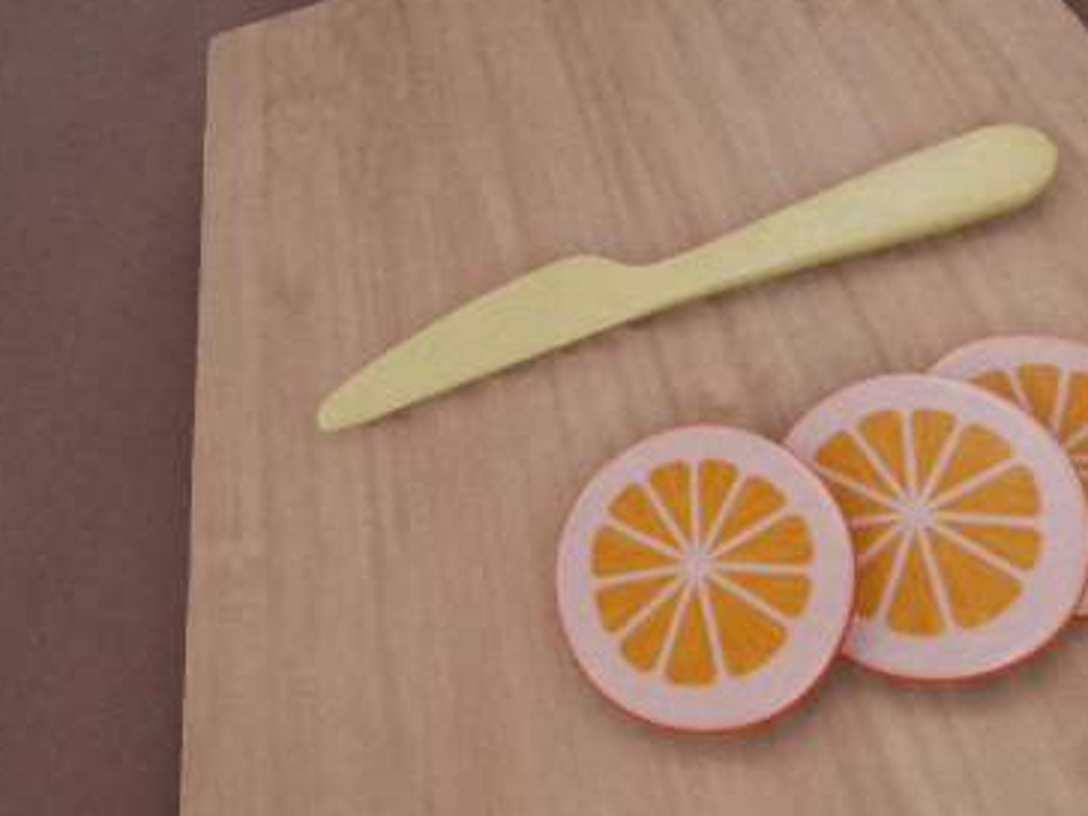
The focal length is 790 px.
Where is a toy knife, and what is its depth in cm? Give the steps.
Location: (526, 313)
Edge pixels: (344, 381), (1054, 146)
Apparent size = √((1054 − 344)² + (381 − 146)²) = 748 px
Physical size ≈ 16.5 cm
Distance = focal length × physical size / apparent size = 790 × 16.5 / 748 = 17.4 cm
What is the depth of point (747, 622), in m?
0.14
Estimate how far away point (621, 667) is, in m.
0.14
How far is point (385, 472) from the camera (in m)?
0.17
